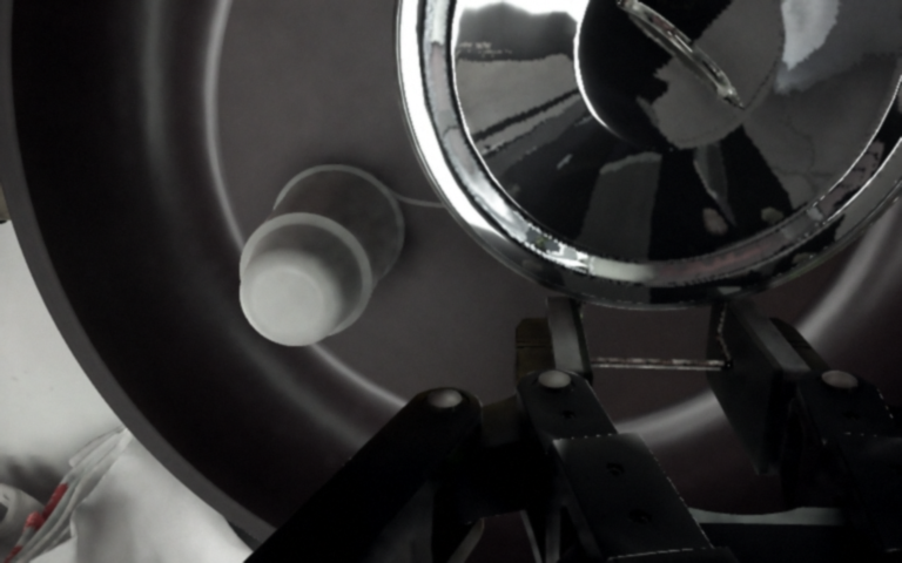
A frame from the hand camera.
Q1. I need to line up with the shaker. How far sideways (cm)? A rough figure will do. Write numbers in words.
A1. Left: eight centimetres

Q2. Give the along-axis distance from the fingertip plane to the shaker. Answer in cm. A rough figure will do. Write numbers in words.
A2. Three centimetres

